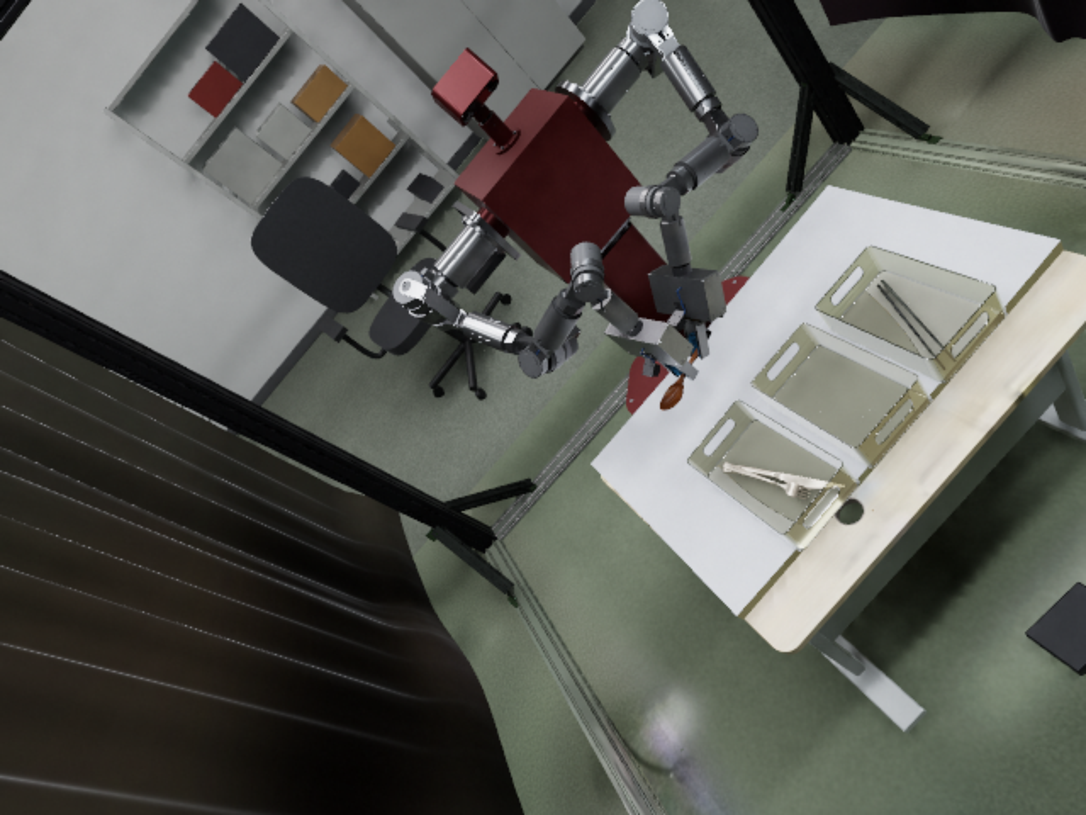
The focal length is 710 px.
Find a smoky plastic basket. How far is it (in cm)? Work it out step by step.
Pixel: (961, 306)
Endpoints: (841, 275), (983, 341)
Apparent span = sqrt((983 - 841)^2 + (341 - 275)^2) = 157 px
Actual span ≈ 27.2 cm
Distance from the camera = focal length * actual span / apparent span = 710 * 27.2 / 157 = 123.0 cm
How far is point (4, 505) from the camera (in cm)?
161.6
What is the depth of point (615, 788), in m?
1.854
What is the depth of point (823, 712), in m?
1.629
